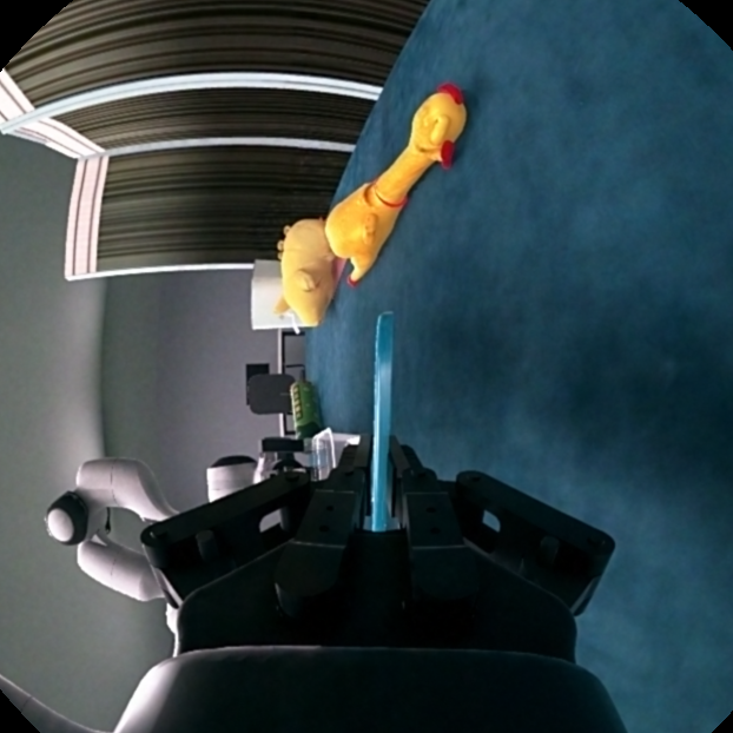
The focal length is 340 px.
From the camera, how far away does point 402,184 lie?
26.6 centimetres

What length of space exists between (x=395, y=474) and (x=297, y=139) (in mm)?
1358

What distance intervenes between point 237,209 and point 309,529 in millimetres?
1298

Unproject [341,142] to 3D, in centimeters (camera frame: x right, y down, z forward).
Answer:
(-10.3, -86.9, 109.6)

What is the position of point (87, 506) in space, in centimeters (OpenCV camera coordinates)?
(-59.0, 28.3, 48.9)

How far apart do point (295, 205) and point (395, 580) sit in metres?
1.32

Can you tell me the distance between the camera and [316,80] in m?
0.60

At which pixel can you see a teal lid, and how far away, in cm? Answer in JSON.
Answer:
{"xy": [382, 418], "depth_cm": 12.7}

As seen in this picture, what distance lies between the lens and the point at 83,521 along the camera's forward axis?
0.46 m

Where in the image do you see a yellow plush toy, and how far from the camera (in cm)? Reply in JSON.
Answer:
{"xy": [310, 238], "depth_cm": 58.0}

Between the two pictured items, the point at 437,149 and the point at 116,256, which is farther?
the point at 116,256

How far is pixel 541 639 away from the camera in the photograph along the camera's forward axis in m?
0.04

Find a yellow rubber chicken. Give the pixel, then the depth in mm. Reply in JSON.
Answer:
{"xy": [351, 223], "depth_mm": 329}

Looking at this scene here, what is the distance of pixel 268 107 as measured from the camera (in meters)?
0.78

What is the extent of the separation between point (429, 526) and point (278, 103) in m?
1.09

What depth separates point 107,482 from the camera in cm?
51.4

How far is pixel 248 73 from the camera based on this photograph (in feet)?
1.80

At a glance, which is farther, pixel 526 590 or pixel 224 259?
pixel 224 259

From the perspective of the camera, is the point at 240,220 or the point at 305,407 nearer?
the point at 305,407

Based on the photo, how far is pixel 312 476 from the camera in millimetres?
555
